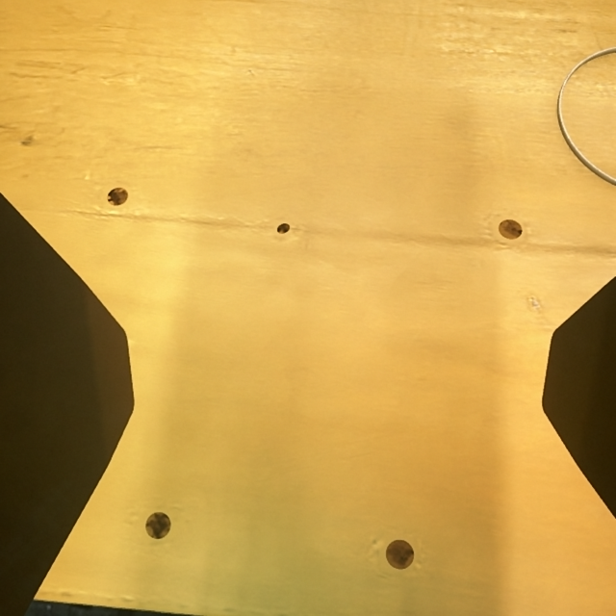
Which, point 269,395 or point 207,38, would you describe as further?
point 207,38

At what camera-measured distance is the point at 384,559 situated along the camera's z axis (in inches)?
8.66

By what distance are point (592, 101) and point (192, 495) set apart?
9.19 inches

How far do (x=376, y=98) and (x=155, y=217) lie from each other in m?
0.109

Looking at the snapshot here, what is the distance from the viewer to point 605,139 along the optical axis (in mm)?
286

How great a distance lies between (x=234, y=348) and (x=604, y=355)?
0.186 metres

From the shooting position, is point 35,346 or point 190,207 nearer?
point 35,346

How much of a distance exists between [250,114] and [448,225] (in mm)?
98

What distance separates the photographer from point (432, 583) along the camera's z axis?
0.712 feet

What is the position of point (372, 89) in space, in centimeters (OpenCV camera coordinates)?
(2.8, -9.6, 29.7)

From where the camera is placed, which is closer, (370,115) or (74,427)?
(74,427)

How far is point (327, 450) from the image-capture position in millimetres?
234

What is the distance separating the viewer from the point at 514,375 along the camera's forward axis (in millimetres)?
245

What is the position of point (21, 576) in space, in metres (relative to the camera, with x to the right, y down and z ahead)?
(-0.025, 0.024, 0.059)

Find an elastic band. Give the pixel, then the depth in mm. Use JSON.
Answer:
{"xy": [603, 52], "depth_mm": 302}

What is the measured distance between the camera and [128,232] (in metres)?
0.269

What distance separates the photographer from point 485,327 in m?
0.252

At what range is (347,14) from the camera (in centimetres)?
31.5
